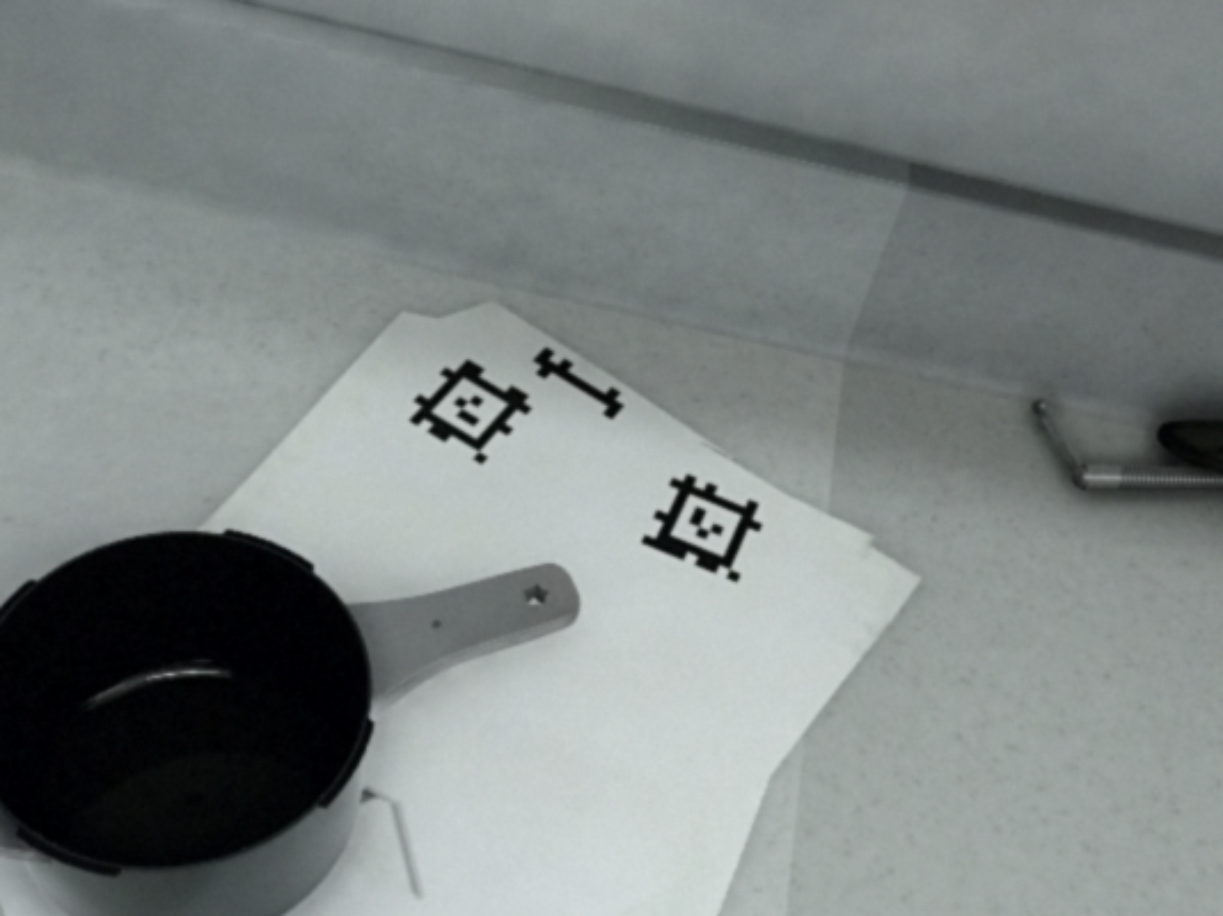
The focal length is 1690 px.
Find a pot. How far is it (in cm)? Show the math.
Position in the image: (133, 784)
Edges: (89, 549), (359, 810)
Size in pixels = √((359 − 89)² + (810 − 549)²) = 376 px
Real size ≈ 11.5 cm
Distance = focal length × real size ÷ size in pixels = 1690 × 11.5 ÷ 376 = 51.7 cm
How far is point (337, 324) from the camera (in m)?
0.685
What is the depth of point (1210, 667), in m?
0.683
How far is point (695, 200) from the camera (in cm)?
67.2
